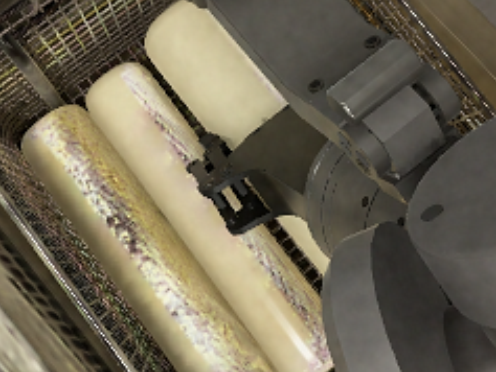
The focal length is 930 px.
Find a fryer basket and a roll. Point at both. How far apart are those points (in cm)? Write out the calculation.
Fryer basket: pixel (9, 180), depth ≈ 42.7 cm
Roll: pixel (235, 362), depth ≈ 44.7 cm
Offset in the image plane ≈ 13.7 cm
Depth offset = 44.7 - 42.7 = 2.0 cm
Distance = √(offset in the image plane² + depth offset²) = √(13.7² + 2.0²) = 13.8 cm
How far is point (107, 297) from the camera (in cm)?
44.8
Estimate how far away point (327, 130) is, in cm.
26.4
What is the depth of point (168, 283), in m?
0.457
